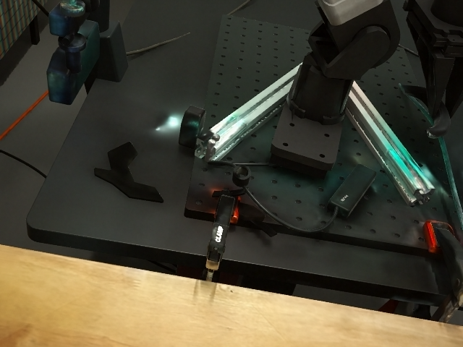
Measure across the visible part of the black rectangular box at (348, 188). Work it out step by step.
Real size ≈ 2.5 cm
Opposite edges: (342, 183), (361, 197)
Size in pixels = √((361 - 342)² + (197 - 183)²) = 24 px
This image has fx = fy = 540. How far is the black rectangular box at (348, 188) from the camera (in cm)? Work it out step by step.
Distance = focal length · real size / size in pixels = 540 · 2.5 / 24 = 56.2 cm
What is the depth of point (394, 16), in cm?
53.3
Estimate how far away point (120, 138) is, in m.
0.609
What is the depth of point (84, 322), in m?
0.431
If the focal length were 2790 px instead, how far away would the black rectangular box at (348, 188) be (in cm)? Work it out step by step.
Distance = focal length · real size / size in pixels = 2790 · 2.5 / 24 = 290.6 cm
